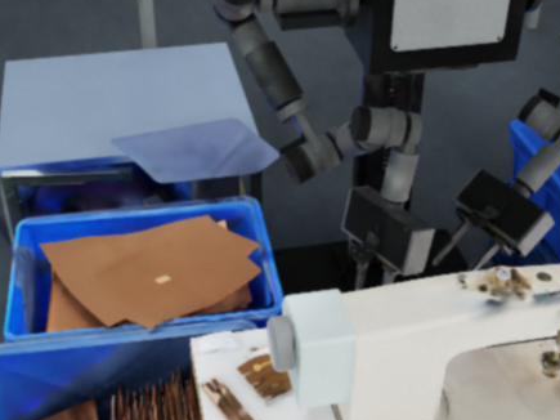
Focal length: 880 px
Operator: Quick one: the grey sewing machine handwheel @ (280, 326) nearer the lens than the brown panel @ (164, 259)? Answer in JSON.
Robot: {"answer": true}
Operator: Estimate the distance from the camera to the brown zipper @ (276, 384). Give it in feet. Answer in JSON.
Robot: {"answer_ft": 4.5}
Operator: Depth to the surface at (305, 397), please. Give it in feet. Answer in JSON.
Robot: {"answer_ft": 4.1}
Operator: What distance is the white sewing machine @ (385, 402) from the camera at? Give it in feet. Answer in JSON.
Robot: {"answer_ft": 4.2}
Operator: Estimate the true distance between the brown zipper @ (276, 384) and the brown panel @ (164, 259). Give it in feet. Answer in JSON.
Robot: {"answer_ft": 1.6}
